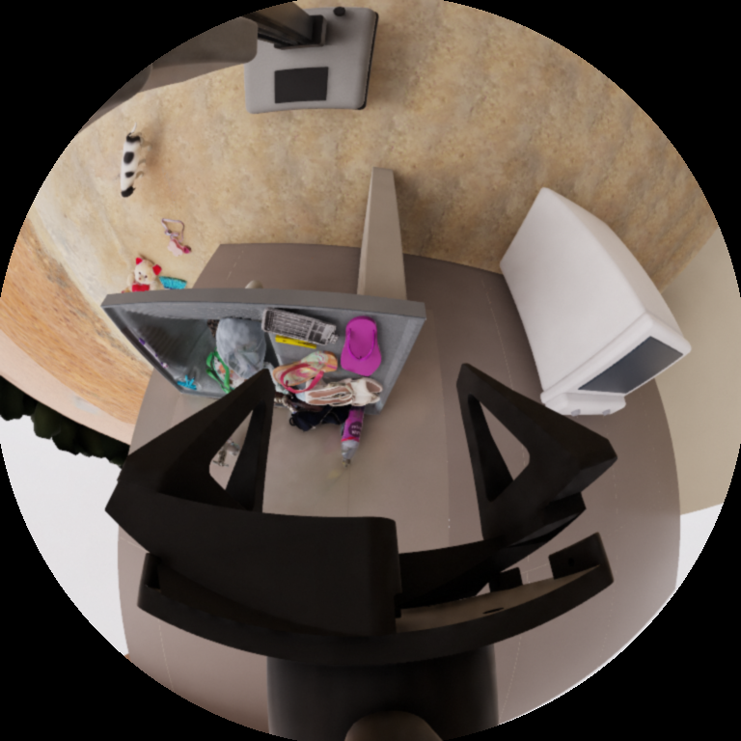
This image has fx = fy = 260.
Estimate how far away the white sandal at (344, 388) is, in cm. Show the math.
Actual size ~ 22.0 cm
Endpoints: (308, 390), (382, 387)
Size in the image = sqrt((382 - 308)**2 + (390 - 387)**2) = 74 px
Depth = focal length * actual size / size in the image = 260 * 22.0 / 74 = 77.3 cm
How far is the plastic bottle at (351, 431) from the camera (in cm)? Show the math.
Actual size ~ 18.7 cm
Endpoints: (347, 459), (356, 406)
Size in the image = sqrt((356 - 347)**2 + (459 - 406)**2) = 54 px
Depth = focal length * actual size / size in the image = 260 * 18.7 / 54 = 90.0 cm
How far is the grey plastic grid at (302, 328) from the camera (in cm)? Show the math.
Actual size ~ 16.4 cm
Endpoints: (262, 318), (338, 337)
Size in the image = sqrt((338 - 262)**2 + (337 - 318)**2) = 78 px
Depth = focal length * actual size / size in the image = 260 * 16.4 / 78 = 54.7 cm
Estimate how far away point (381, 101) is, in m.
0.69
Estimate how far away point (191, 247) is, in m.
1.37
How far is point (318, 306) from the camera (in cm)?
46.4
